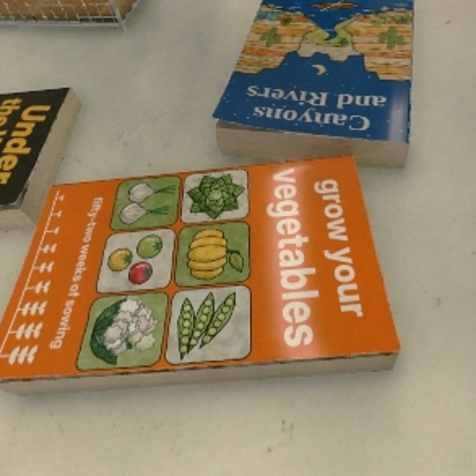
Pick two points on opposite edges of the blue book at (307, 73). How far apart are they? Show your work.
Actual size ≈ 13.0 cm
Edge pixels: (234, 71), (412, 77)
Size in pixels = √((412 - 234)² + (77 - 71)²) = 178 px
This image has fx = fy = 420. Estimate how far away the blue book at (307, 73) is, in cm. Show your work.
Distance from the camera = focal length · actual size / size in pixels = 420 · 13.0 / 178 = 30.7 cm
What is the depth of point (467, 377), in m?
0.209
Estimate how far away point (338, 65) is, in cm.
31.5
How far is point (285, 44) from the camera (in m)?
0.335
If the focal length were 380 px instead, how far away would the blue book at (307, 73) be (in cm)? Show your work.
Distance from the camera = focal length · actual size / size in pixels = 380 · 13.0 / 178 = 27.8 cm
